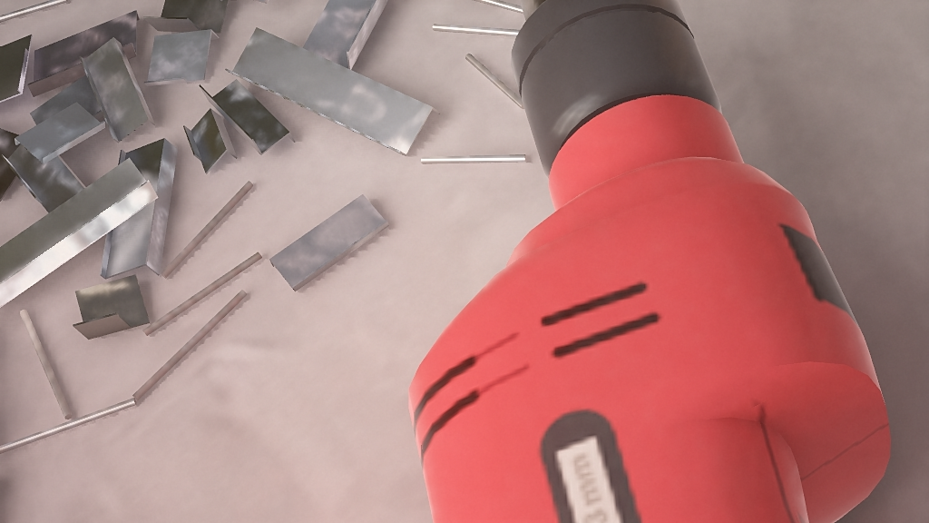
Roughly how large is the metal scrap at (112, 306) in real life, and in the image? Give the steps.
Physical span ≈ 1.6 cm
Opposite edges: (81, 315), (143, 298)
Span in the image = √((143 − 81)² + (315 − 298)²) = 64 px
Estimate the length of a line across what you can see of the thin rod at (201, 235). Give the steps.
Physical span ≈ 3.3 cm
Opposite edges: (163, 276), (251, 183)
Span in the image = √((251 − 163)² + (276 − 183)²) = 128 px
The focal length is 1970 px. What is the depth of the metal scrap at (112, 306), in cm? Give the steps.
Distance from the camera = focal length × physical span ÷ span in the image = 1970 × 1.6 ÷ 64 = 49.2 cm
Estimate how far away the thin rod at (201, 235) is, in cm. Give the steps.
Distance from the camera = focal length × physical span ÷ span in the image = 1970 × 3.3 ÷ 128 = 50.8 cm
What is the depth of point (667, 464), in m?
0.330
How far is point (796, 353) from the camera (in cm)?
33.9
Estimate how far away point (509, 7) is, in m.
0.506
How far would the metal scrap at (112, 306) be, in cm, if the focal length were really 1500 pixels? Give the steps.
Distance from the camera = focal length × physical span ÷ span in the image = 1500 × 1.6 ÷ 64 = 37.5 cm
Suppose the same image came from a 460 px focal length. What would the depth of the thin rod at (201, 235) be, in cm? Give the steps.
Distance from the camera = focal length × physical span ÷ span in the image = 460 × 3.3 ÷ 128 = 11.9 cm
